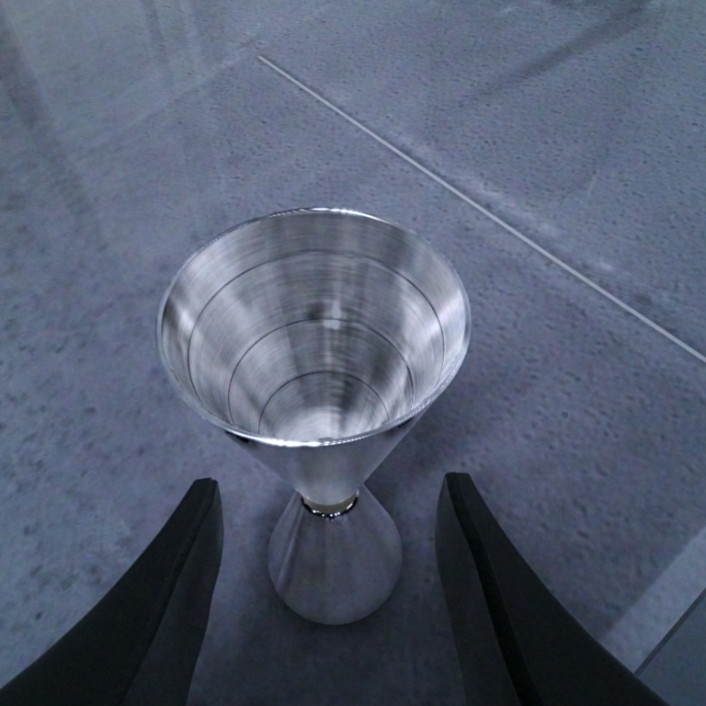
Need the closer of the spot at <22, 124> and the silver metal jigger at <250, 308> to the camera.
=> The silver metal jigger at <250, 308>.
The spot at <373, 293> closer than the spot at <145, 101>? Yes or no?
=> Yes.
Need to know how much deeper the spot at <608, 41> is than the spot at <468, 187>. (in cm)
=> 9.6 cm.
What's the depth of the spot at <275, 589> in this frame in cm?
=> 16.9 cm.
